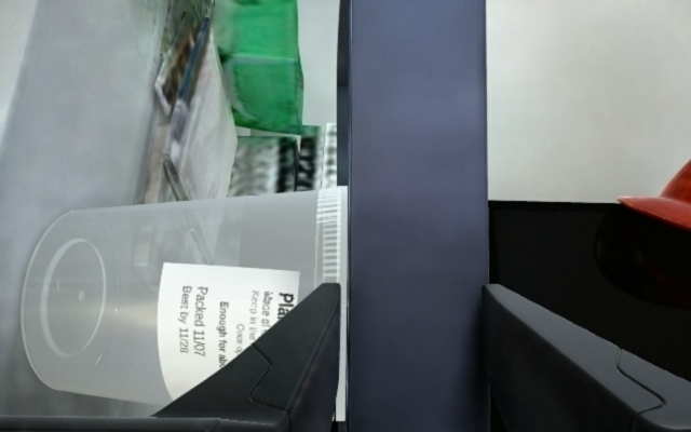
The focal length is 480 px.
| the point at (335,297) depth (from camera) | 9.5cm |
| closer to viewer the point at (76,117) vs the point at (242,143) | The point at (76,117) |
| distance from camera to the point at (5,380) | 18.5cm |
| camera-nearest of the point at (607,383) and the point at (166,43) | The point at (607,383) |
